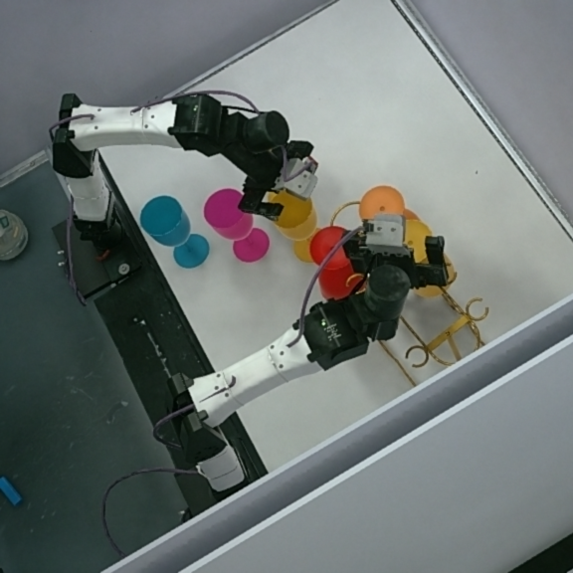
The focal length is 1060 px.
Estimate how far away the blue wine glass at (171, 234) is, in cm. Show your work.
Real size ≈ 6.8 cm
Edges: (163, 244), (188, 218)
Size in pixels = √((188 − 163)² + (244 − 218)²) = 36 px
Depth = focal length × real size / size in pixels = 1060 × 6.8 / 36 = 200.2 cm
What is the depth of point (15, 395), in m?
2.07
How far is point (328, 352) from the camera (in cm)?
146.6
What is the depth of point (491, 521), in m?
1.42
